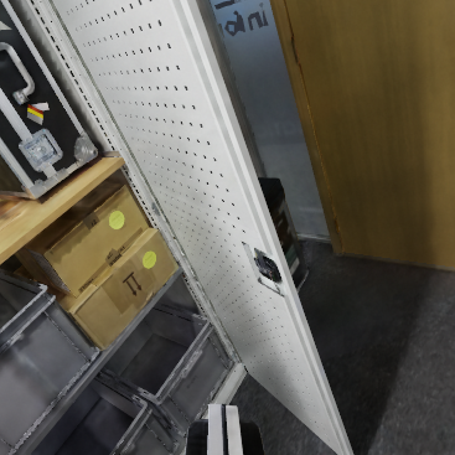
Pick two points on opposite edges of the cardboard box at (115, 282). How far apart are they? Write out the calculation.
Real span ~ 42.1 cm
Edge pixels: (73, 320), (164, 239)
Span in the image = sqrt((164 - 73)**2 + (320 - 239)**2) = 122 px
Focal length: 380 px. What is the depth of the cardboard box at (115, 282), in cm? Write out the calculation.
Depth = focal length * real span / span in the image = 380 * 42.1 / 122 = 131.1 cm
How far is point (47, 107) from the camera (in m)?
1.143
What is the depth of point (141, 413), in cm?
142.7
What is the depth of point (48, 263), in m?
1.154
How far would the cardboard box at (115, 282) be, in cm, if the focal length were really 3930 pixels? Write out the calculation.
Depth = focal length * real span / span in the image = 3930 * 42.1 / 122 = 1356.2 cm
